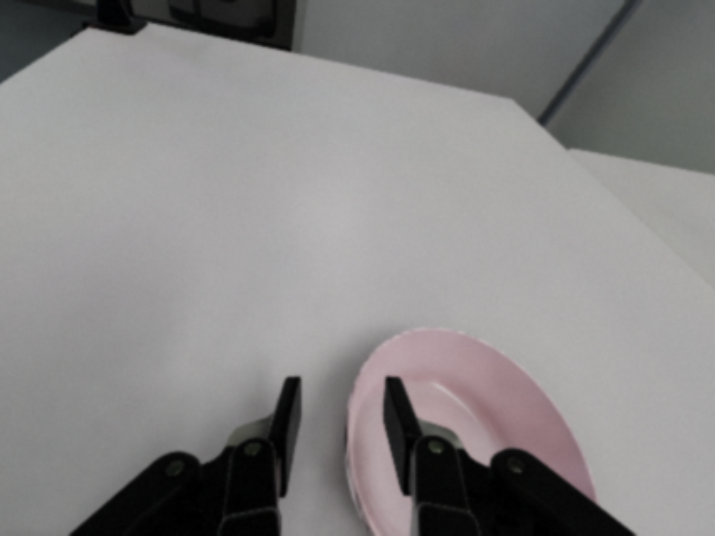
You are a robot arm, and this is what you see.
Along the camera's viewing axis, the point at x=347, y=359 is 8 inches out.
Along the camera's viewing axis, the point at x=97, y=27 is 17 inches out.
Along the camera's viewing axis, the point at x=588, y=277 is 13 inches out.
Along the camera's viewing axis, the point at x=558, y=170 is 20 inches out.
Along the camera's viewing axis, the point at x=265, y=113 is 15 inches out.
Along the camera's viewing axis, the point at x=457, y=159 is 17 inches out.
